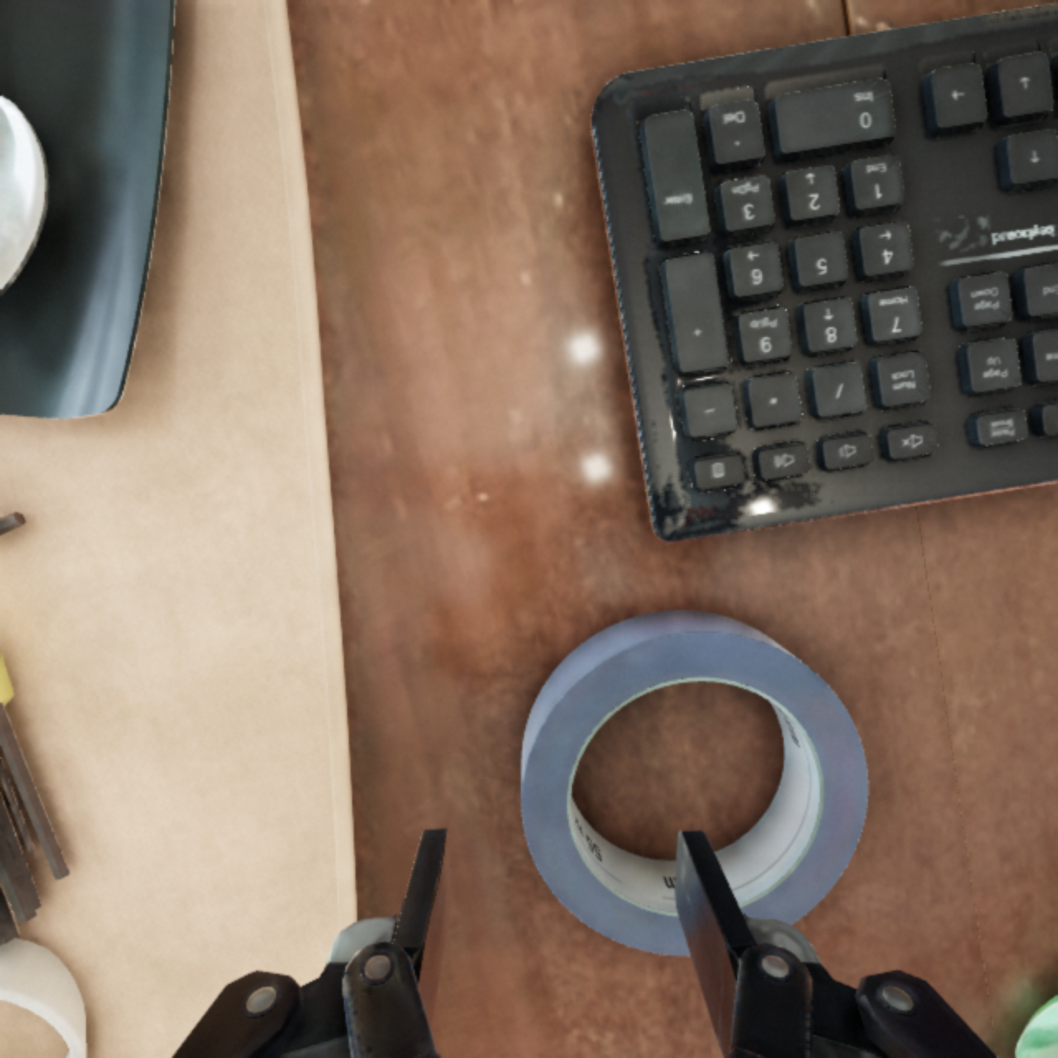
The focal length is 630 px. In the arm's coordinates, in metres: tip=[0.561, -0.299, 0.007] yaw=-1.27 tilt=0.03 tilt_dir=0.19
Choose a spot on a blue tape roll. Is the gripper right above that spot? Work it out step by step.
Blue tape roll: pixel (627, 906)
Spot straight below the gripper: (555, 780)
Gap right in the picture ≈ 0.023 m
Gap up in the picture ≈ -0.043 m
Picture right, in the arm's axes = (cos(yaw), sin(yaw)) = (cos(-1.27), sin(-1.27)) = (0.296, -0.955)
Picture up, in the arm's axes = (-sin(yaw), cos(yaw)) = (0.955, 0.296)
Move = gap right * picture right + gap up * picture up = 0.023 * (0.296, -0.955) + (-0.043) * (0.955, 0.296) = (-0.034, -0.035) m
New position = tip + move = (0.561, -0.299) + (-0.034, -0.035) = (0.527, -0.334) m
Distance to move = sqrt((-0.034)^2 + (-0.035)^2) = 0.049 m
Lined up (within 0.02 m)? 0.049 >= 0.02, so no
